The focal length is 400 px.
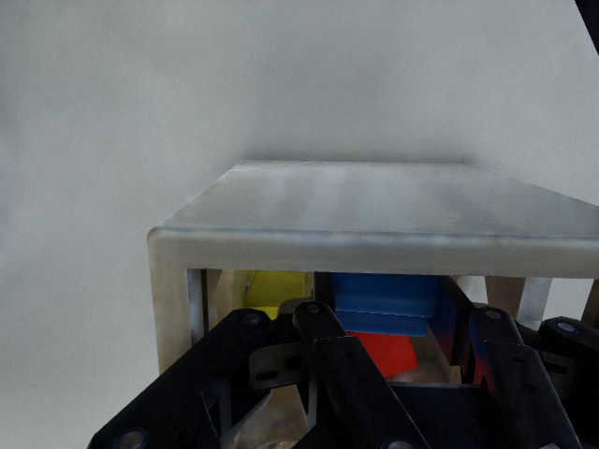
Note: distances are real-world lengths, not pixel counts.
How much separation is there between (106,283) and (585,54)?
316mm

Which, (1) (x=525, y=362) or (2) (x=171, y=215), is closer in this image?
(1) (x=525, y=362)

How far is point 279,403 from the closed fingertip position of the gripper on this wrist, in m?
0.101

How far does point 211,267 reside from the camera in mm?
102

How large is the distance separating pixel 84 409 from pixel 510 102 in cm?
35.1

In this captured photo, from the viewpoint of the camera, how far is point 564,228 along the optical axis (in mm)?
107

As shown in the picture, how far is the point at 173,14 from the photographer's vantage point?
0.711 ft

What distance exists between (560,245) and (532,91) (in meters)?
0.163

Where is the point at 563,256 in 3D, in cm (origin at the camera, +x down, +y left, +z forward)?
(0.8, -6.6, 9.9)

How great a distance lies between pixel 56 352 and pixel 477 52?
0.330m

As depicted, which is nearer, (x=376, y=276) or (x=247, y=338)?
(x=247, y=338)

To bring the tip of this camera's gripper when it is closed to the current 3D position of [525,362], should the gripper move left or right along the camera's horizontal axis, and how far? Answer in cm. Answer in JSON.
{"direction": "right", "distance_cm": 1.8}

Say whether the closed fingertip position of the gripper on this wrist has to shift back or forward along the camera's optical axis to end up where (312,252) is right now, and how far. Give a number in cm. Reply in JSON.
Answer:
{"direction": "back", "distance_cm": 6.8}

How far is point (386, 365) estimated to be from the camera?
0.203 meters

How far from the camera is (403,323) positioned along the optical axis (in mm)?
161

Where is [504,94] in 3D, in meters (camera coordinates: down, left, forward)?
(-0.073, -0.115, 0.224)

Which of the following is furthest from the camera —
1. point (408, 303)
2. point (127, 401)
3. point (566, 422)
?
point (127, 401)

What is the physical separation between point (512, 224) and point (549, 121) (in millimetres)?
156

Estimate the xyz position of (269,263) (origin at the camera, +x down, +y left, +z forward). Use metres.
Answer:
(0.010, 0.008, 0.101)

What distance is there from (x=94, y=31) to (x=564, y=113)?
0.268 metres

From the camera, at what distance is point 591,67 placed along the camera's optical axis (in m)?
0.219

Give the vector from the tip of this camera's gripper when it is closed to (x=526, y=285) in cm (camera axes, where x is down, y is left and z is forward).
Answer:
(0.0, -6.1, -0.5)

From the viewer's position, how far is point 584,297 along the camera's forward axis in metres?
0.258

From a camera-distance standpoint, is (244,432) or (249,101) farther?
(249,101)

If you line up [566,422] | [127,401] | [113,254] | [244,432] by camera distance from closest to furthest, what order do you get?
1. [566,422]
2. [244,432]
3. [113,254]
4. [127,401]

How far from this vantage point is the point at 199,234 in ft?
0.328

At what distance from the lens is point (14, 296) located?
26.7 centimetres
